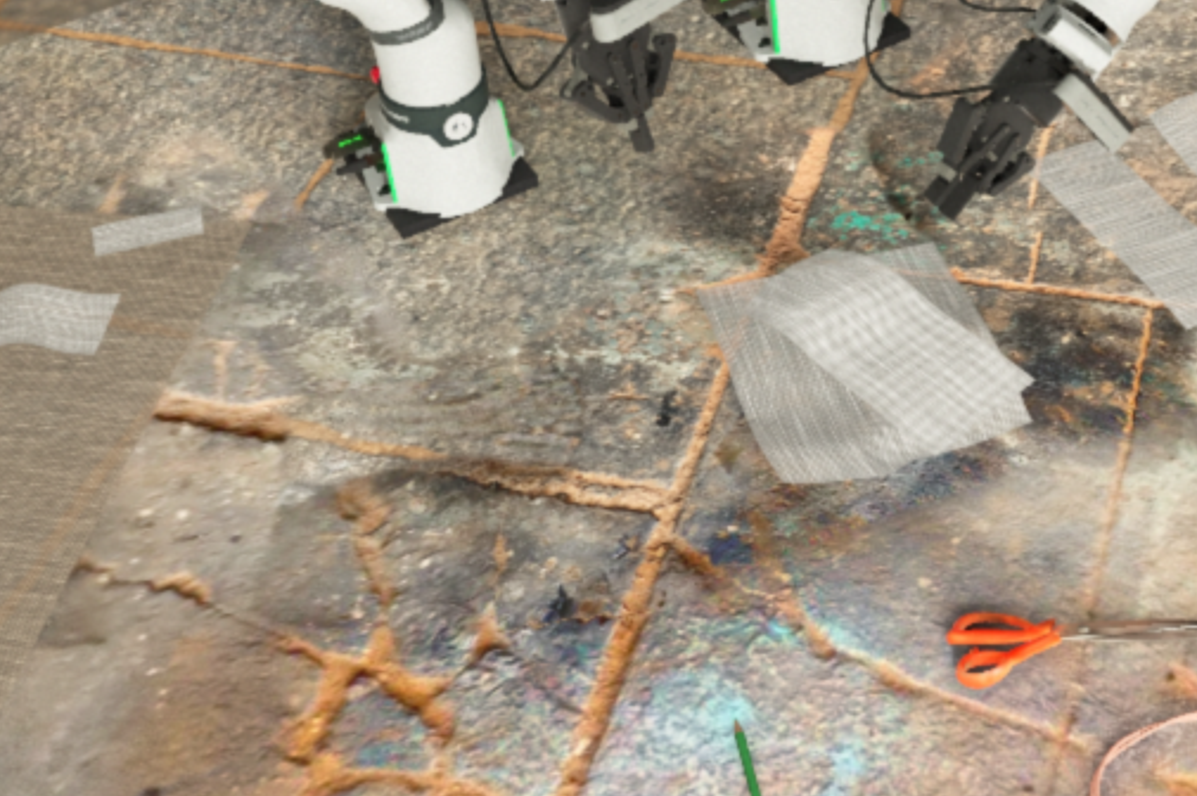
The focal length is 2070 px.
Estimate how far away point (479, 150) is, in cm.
228.4
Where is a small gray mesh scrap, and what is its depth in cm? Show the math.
Position in the image: (119, 233)
Opposite edges: (92, 242), (201, 218)
Apparent size = √((201 - 92)² + (242 - 218)²) = 112 px
Physical size ≈ 12.6 cm
Distance = focal length × physical size / apparent size = 2070 × 12.6 / 112 = 232.9 cm
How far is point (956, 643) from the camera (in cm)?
178.4
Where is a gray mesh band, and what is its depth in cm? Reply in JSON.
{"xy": [1157, 249], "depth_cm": 213.3}
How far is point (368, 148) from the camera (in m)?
2.40
